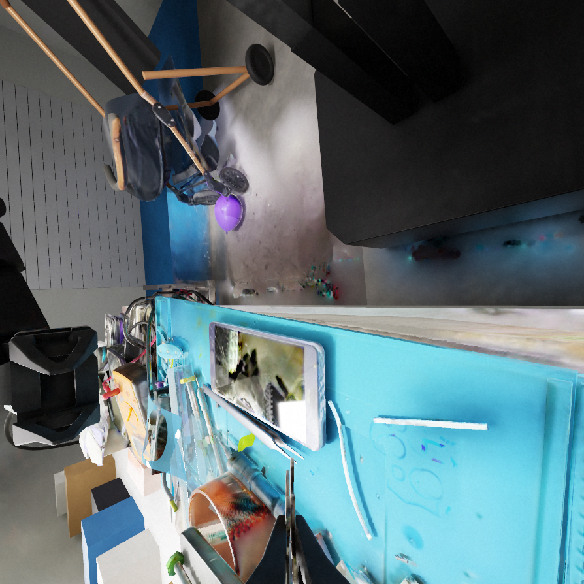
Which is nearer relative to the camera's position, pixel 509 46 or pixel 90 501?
pixel 509 46

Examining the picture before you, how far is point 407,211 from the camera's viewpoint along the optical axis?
694 mm

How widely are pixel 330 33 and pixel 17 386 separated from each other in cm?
63.1

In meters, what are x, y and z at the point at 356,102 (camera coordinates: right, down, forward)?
(0.171, -0.514, 0.779)

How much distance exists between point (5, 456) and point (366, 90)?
2111 millimetres

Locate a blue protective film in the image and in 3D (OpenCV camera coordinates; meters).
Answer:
[175,422], at (-0.137, 0.152, 0.317)

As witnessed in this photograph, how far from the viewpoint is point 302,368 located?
19.1 cm

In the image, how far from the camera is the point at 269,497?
0.721ft

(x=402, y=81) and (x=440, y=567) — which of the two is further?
(x=402, y=81)

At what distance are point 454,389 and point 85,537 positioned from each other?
0.86 meters

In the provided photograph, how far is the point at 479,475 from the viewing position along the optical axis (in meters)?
0.13

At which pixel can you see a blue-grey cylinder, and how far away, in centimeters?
(255,481), 23.3 centimeters

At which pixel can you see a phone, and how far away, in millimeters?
[289,368], 200 millimeters

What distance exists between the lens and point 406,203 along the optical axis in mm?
695

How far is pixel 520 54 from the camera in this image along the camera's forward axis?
1.769 feet

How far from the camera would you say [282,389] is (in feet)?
0.68

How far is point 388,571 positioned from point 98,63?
72.32 inches

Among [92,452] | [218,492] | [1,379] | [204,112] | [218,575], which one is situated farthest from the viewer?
[204,112]

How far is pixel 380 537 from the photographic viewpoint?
6.51 inches

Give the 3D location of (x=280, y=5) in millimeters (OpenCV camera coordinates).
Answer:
(-18, -398, 392)
